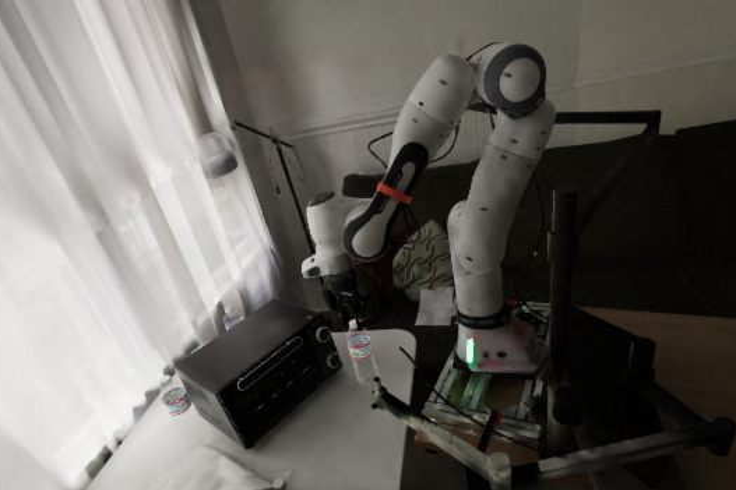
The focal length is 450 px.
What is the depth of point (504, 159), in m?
0.889
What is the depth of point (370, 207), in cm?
88.8
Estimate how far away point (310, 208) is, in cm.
97.9
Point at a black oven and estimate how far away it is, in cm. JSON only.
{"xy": [284, 359], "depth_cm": 114.5}
